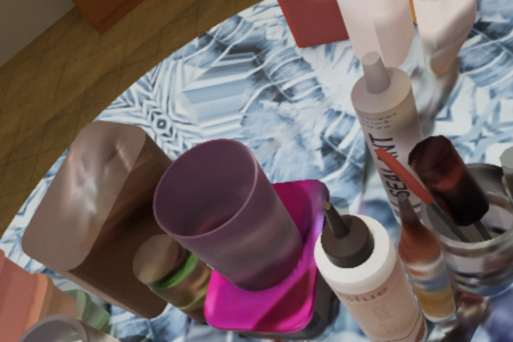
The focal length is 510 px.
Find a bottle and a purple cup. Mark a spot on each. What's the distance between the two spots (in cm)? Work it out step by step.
Bottle: at (433, 286), depth ≈ 42.4 cm
Purple cup: at (253, 234), depth ≈ 42.3 cm
Gap in the image plane ≈ 15.7 cm
Depth gap = 42.4 − 42.3 = 0.1 cm
Straight-line distance = √(gap in the image plane² + depth gap²) = √(15.7² + 0.1²) = 15.7 cm
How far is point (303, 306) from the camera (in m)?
0.48
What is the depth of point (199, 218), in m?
0.50
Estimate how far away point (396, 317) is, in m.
0.41
